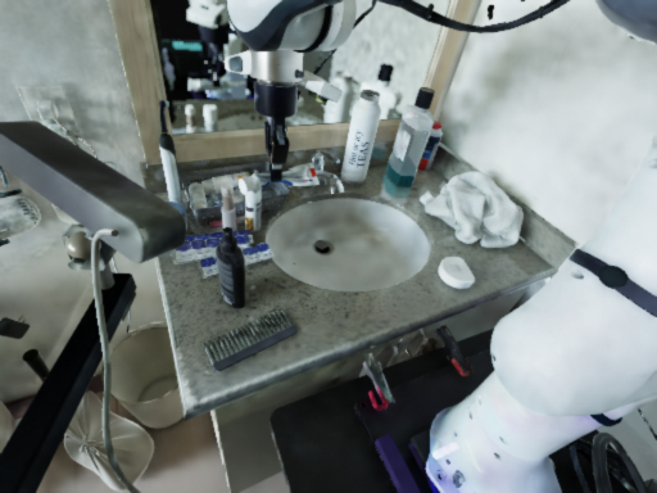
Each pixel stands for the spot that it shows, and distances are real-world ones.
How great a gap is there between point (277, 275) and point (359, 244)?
15.01 inches

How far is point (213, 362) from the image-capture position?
0.555 meters

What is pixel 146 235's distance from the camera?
201mm

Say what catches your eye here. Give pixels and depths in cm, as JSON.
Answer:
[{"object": "white towel", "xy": [485, 213], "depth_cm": 92.5}, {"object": "white capped small bottle", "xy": [254, 218], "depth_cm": 77.8}, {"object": "mouthwash bottle", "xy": [407, 152], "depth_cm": 97.0}, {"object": "black bottle", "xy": [234, 285], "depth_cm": 59.6}, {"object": "tall white bottle", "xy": [365, 122], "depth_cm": 88.1}, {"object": "electric toothbrush", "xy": [171, 175], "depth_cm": 74.8}]

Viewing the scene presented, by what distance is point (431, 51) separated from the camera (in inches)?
37.45

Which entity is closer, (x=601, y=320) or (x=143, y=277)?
(x=601, y=320)

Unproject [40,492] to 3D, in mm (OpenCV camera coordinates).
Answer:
(-867, 739, 1043)

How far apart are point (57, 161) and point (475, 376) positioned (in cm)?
76.5

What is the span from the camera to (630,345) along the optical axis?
277 millimetres

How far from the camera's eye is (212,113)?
0.800 meters

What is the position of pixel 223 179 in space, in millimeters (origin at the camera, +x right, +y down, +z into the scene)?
(-258, -166, 854)

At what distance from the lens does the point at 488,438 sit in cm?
46.6

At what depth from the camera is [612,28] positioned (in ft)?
2.238

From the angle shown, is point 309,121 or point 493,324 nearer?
point 309,121

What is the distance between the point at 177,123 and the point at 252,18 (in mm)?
454

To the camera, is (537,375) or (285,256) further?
(285,256)

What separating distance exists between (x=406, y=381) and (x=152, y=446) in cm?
90.0

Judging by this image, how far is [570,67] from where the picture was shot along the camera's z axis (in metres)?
0.761
